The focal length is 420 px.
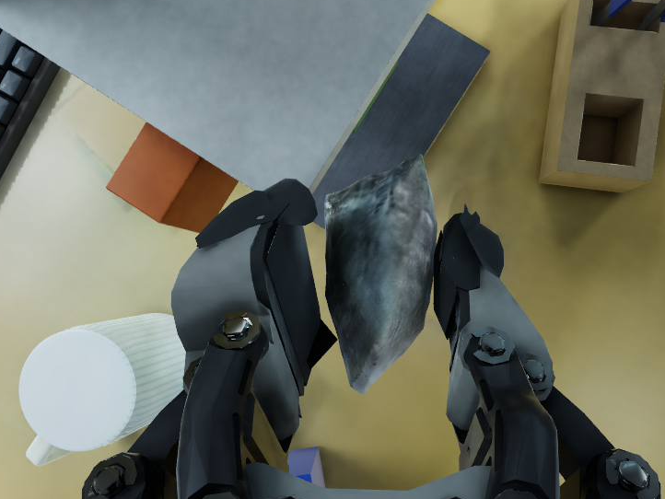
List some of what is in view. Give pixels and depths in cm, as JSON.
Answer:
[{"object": "grey pointed stone", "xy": [376, 319], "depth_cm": 10.4}]

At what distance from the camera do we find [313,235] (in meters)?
0.375

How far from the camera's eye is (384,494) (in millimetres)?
63

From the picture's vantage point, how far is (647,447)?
1.046 feet

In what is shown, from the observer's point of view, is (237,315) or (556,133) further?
(556,133)

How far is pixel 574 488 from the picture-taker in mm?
73

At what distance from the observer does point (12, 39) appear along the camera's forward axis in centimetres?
40.5

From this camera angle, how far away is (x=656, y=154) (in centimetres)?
33.8

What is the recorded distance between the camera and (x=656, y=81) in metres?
0.305

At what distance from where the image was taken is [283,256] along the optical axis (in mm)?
97

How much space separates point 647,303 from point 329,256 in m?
0.336

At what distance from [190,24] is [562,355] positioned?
34.4 centimetres

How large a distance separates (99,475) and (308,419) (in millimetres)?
308

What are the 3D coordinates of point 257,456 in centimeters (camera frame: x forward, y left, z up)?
(7.6, 1.3, -3.8)

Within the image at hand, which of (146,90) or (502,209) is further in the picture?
(502,209)

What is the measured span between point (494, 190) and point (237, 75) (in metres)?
0.258

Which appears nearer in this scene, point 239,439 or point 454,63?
point 239,439

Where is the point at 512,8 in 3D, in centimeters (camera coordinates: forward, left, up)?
(36.6, -15.6, 20.5)
